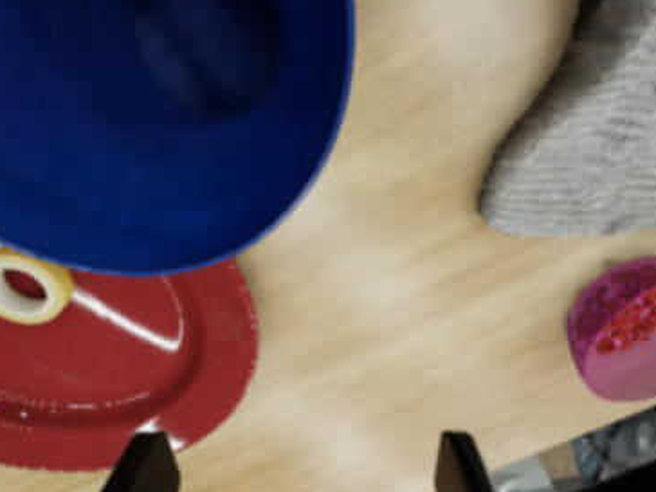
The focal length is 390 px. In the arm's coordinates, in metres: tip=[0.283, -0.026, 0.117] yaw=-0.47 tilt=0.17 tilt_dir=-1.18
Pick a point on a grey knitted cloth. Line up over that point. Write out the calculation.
Grey knitted cloth: pixel (646, 47)
Where the gripper would land: (290, 218)
Gap right in the image: about 0.156 m
Gap up in the image: about 0.087 m
Image right, in the arm's axes = (cos(yaw), sin(yaw)) = (cos(-0.47), sin(-0.47)) = (0.892, -0.453)
Image up, in the arm's axes = (-sin(yaw), cos(yaw)) = (0.453, 0.892)
Move = gap right * image right + gap up * image up = 0.156 * (0.892, -0.453) + 0.087 * (0.453, 0.892) = (0.179, 0.007) m
New position = tip + move = (0.283, -0.026) + (0.179, 0.007) = (0.462, -0.019) m
Length of the move = sqrt(0.179^2 + 0.007^2) = 0.179 m
Lined up before moving (within 0.02 m)? 0.179 >= 0.02, so no
